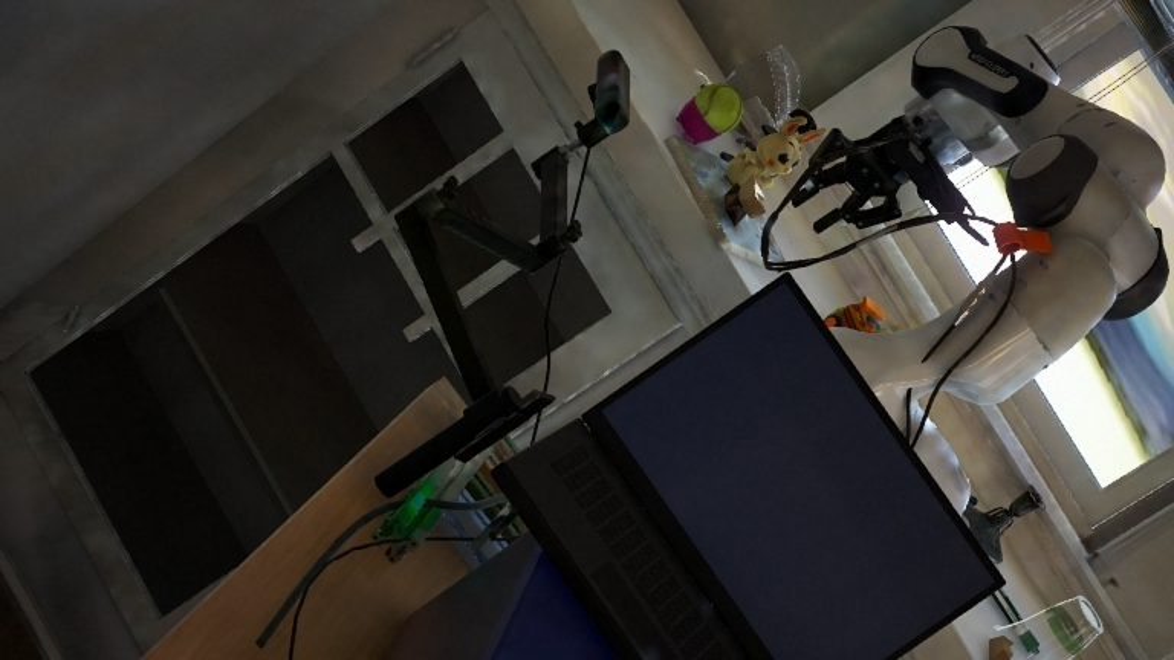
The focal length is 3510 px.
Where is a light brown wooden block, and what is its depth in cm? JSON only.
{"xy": [752, 207], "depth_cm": 426.7}
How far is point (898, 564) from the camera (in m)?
3.38
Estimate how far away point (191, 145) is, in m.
4.47
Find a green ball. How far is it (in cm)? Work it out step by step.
Position in the image: (713, 104)
Edge pixels: (702, 88), (737, 123)
Apparent span = √((737 − 702)² + (123 − 88)²) = 49 px
Physical span ≈ 6.2 cm
Distance = focal length × physical span / apparent span = 3510 × 6.2 / 49 = 444.1 cm
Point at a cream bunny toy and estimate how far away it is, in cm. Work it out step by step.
Position in the image: (780, 148)
Edge pixels: (763, 137), (790, 172)
Apparent span = √((790 − 763)² + (172 − 137)²) = 44 px
Physical span ≈ 5.5 cm
Distance = focal length × physical span / apparent span = 3510 × 5.5 / 44 = 438.8 cm
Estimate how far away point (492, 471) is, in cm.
316.1
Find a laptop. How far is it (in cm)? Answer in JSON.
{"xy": [801, 506], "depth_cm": 338.4}
